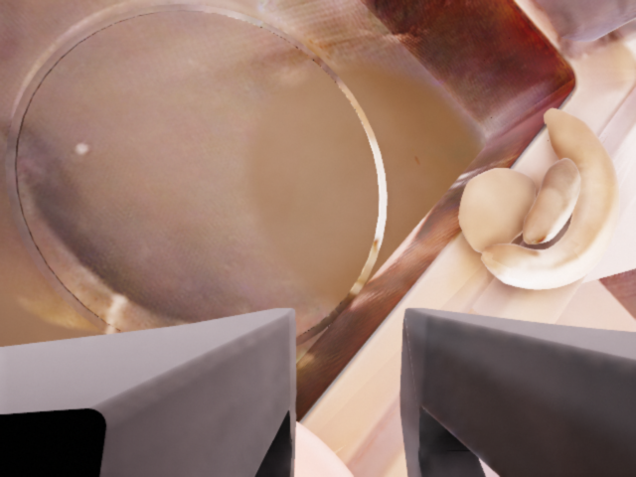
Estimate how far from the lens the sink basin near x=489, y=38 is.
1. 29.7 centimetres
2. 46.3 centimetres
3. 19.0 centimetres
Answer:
2
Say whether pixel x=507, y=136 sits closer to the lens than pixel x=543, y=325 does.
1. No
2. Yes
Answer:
1
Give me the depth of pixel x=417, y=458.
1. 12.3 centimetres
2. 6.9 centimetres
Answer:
2
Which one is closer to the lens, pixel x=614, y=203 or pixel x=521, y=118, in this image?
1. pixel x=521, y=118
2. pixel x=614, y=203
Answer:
2
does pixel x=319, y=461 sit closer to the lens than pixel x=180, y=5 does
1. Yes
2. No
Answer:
1
